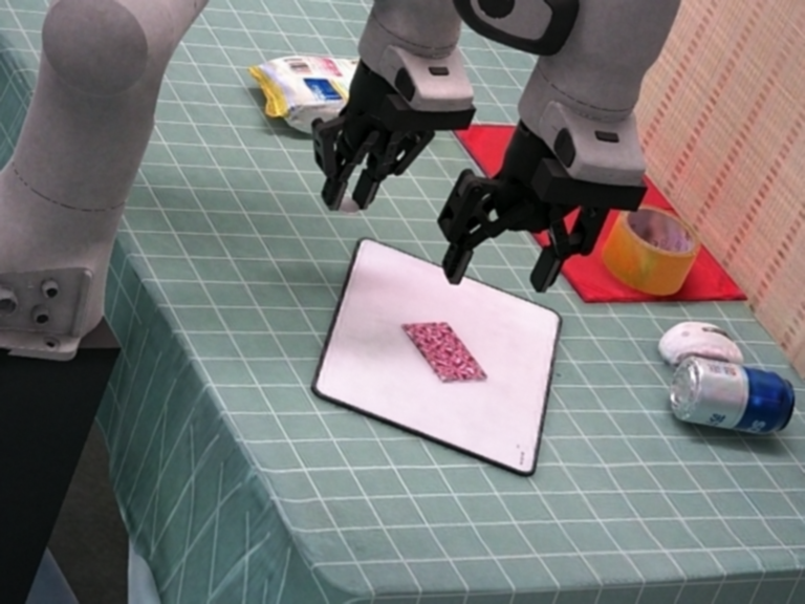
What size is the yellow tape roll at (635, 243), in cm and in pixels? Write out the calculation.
Real size ~ 9.4 cm
Opposite edges: (611, 229), (689, 269)
Size in the image = sqrt((689 - 611)**2 + (269 - 229)**2) = 88 px
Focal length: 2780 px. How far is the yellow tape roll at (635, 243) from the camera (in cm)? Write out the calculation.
Depth = focal length * real size / size in the image = 2780 * 9.4 / 88 = 297.0 cm
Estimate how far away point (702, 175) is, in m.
3.141
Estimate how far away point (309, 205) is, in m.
2.888
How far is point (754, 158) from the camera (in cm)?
306.6
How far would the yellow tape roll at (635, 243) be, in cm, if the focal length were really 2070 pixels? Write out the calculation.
Depth = focal length * real size / size in the image = 2070 * 9.4 / 88 = 221.1 cm
